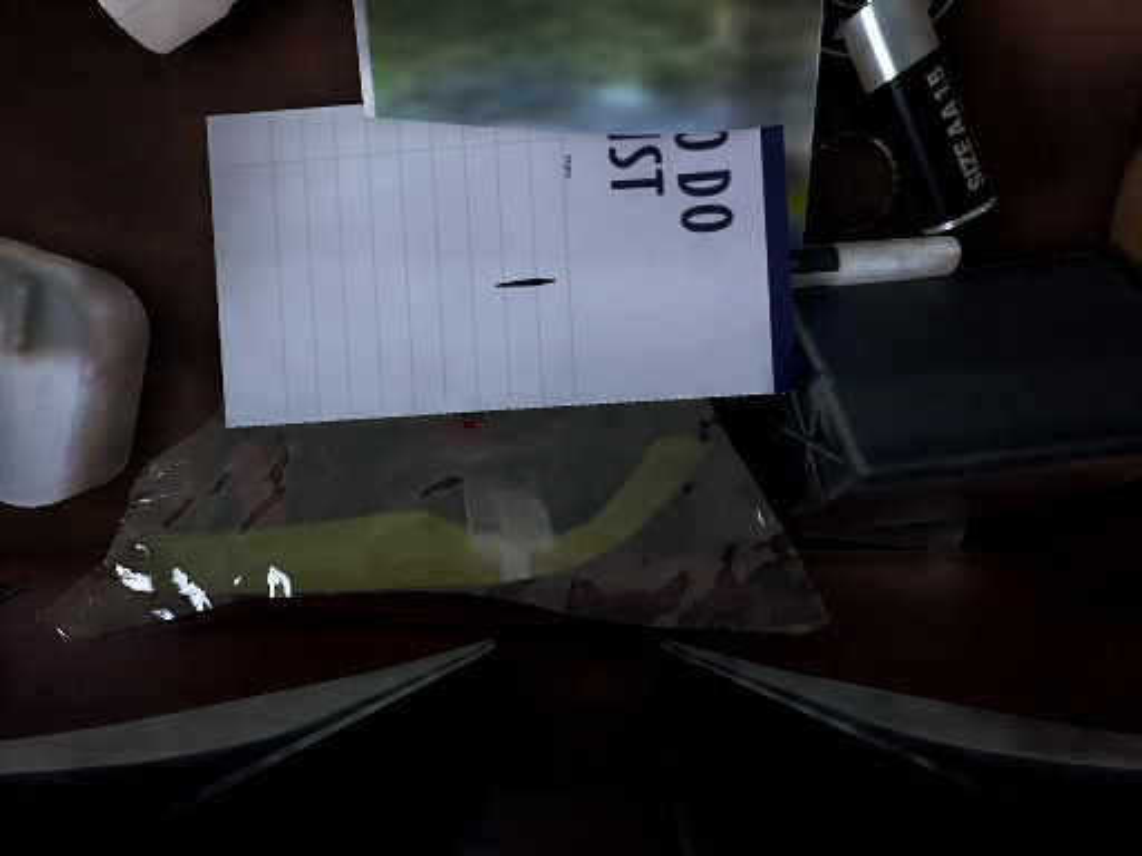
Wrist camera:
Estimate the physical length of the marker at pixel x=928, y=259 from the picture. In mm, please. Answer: 38 millimetres
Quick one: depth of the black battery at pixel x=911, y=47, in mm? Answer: 101 millimetres
